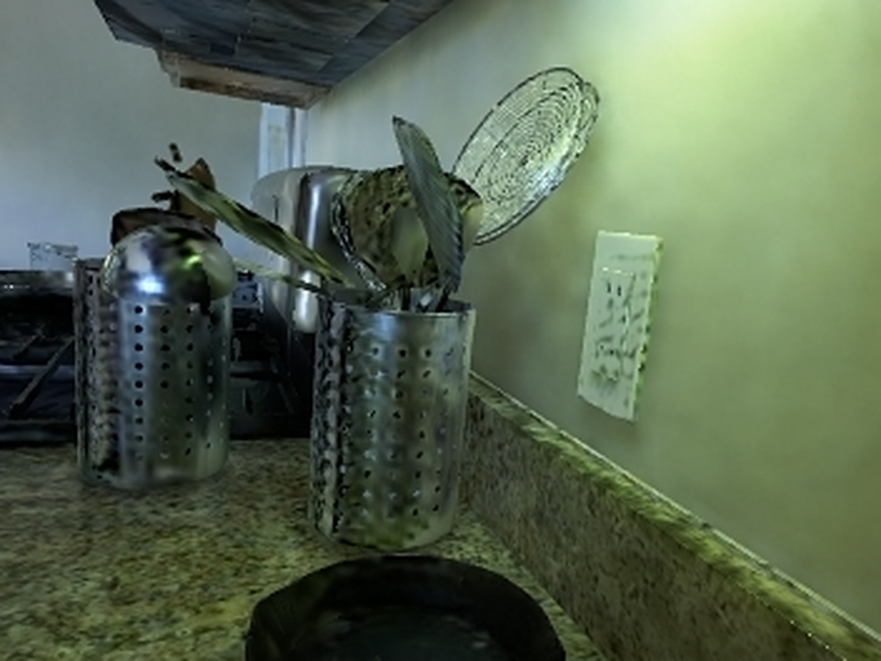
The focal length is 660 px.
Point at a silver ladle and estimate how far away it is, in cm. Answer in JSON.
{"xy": [131, 261], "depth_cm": 39.5}
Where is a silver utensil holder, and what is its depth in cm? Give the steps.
Location: (339, 514)
Opposite edges: (385, 548), (395, 310)
Span in the image = √((395 − 385)² + (548 − 310)²) = 238 px
True span ≈ 17.5 cm
Depth = focal length × true span / span in the image = 660 × 17.5 / 238 = 48.5 cm
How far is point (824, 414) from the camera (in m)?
0.287
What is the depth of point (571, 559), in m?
0.423
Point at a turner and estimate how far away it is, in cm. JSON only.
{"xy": [411, 141], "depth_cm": 35.1}
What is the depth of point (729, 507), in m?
0.338
